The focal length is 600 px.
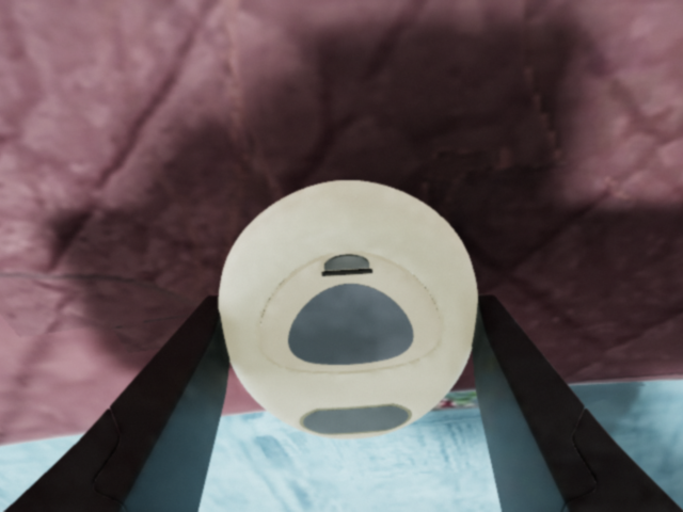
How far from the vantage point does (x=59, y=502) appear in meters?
0.086

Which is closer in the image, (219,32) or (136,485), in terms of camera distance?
(136,485)

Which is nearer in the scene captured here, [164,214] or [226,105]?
[226,105]

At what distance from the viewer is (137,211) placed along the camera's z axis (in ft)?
0.509

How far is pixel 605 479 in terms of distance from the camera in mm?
86

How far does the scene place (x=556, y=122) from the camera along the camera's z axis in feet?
0.449

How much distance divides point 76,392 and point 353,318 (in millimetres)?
132

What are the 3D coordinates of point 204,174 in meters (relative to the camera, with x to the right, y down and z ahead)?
(-0.033, -0.020, 0.148)

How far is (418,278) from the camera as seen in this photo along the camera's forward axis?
111mm

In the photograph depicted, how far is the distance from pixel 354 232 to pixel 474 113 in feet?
0.167

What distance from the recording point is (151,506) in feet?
0.312

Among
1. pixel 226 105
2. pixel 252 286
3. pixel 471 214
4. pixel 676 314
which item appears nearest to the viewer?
pixel 252 286

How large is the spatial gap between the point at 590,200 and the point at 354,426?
82mm

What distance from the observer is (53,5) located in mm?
119

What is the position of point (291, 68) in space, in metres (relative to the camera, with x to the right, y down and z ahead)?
(-0.011, -0.040, 0.129)

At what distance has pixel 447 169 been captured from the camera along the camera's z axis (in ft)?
0.481
